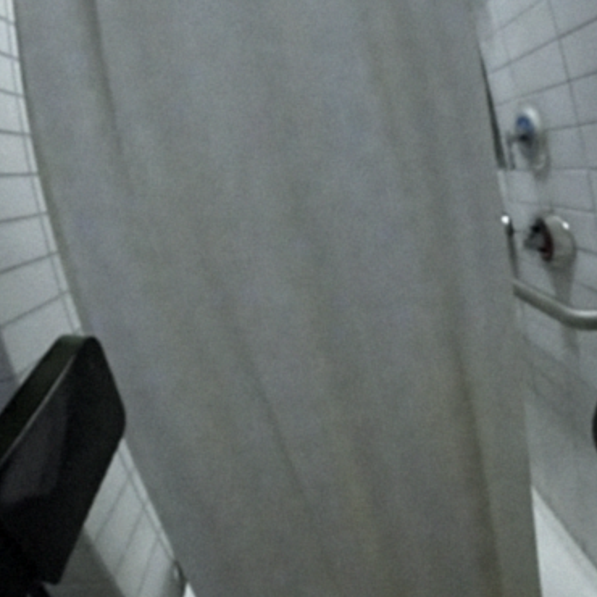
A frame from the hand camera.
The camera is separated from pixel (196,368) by 77.0 cm.
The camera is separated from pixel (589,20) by 61.9 cm.
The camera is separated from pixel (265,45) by 69.0 cm.
